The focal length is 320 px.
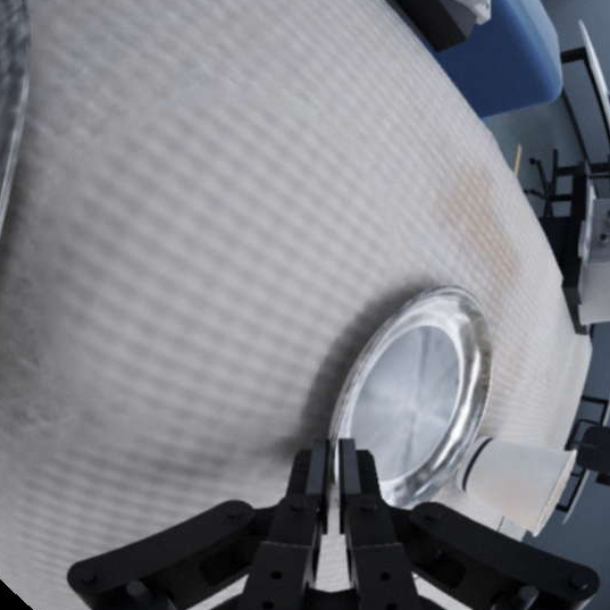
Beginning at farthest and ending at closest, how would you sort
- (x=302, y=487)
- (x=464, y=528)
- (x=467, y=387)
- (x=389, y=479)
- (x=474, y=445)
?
(x=474, y=445) → (x=467, y=387) → (x=389, y=479) → (x=302, y=487) → (x=464, y=528)

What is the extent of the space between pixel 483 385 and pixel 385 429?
3.54 inches

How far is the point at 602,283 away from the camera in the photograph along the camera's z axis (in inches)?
11.61

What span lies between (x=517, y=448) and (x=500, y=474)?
27 mm

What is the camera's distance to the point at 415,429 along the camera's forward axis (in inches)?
6.82

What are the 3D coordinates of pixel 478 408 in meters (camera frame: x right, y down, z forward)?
(0.118, 0.077, 0.198)

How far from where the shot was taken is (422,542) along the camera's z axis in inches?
2.87

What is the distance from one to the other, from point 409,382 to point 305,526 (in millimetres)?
105

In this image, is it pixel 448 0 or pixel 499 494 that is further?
pixel 499 494

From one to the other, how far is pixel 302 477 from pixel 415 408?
0.088 metres

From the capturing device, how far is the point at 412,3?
0.414ft

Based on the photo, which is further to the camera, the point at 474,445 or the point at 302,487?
the point at 474,445

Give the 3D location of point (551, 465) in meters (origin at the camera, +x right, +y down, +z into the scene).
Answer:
(0.167, 0.124, 0.165)

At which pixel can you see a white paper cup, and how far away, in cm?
(533, 486), 16.4 cm

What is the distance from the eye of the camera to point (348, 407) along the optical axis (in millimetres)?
142

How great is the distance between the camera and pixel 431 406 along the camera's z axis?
17.9 cm

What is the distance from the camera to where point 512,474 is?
7.17 inches

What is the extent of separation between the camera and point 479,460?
21.1cm
